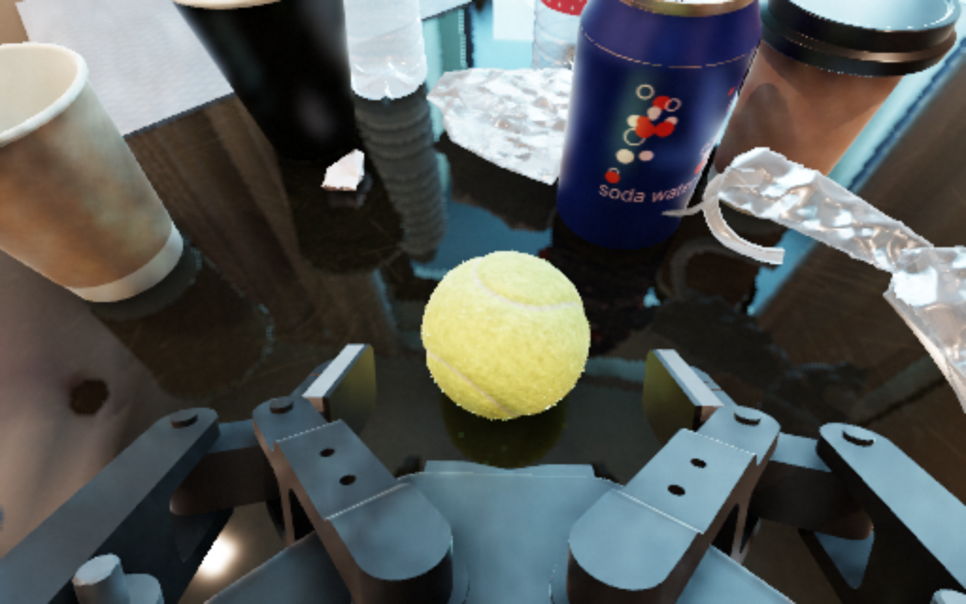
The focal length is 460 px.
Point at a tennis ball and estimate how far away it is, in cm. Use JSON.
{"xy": [506, 329], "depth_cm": 14.4}
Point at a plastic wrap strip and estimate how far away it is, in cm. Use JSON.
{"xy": [814, 199], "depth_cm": 17.5}
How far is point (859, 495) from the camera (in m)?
0.080
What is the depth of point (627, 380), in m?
0.197
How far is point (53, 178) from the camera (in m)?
0.174
